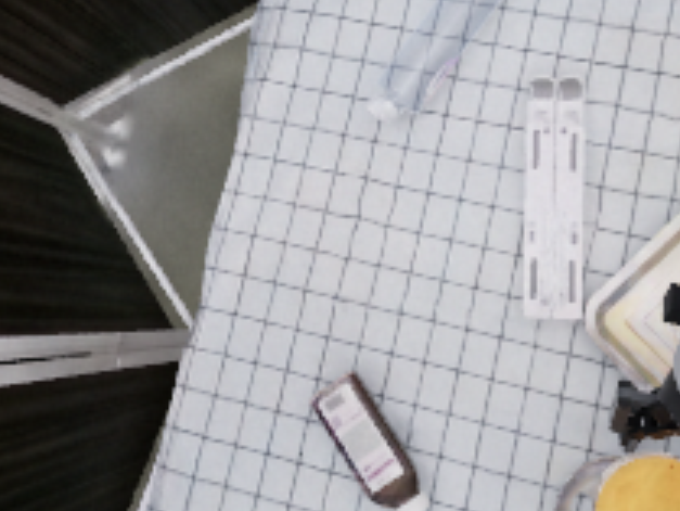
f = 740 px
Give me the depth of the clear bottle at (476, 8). 81.1 centimeters.
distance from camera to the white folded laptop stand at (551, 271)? 81.0 centimeters.
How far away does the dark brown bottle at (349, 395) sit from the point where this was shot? 82.1 centimeters.
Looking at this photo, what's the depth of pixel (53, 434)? 111.5 centimeters.
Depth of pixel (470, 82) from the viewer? 86.3 centimeters.
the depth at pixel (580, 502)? 80.2 centimeters.
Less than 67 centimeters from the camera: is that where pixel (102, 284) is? No.
